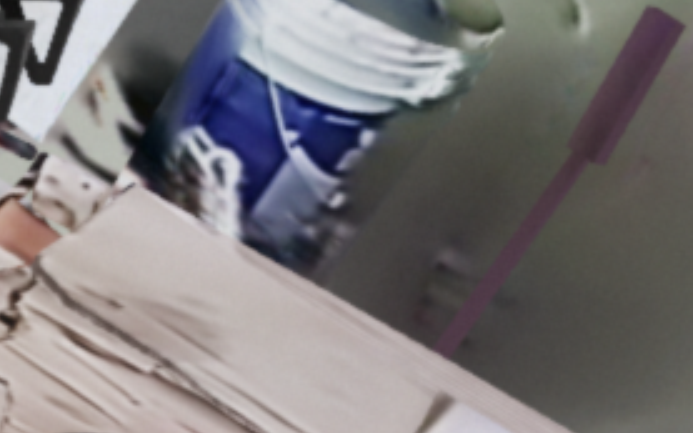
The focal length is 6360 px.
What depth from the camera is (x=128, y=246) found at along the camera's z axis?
5.039 meters

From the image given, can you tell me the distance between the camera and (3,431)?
15.412 ft

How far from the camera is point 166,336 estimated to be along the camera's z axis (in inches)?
194.18

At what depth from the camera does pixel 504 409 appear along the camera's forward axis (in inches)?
201.32

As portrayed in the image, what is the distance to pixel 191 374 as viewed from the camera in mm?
4897

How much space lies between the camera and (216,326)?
4.989 m

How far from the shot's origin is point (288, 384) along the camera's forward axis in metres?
4.961
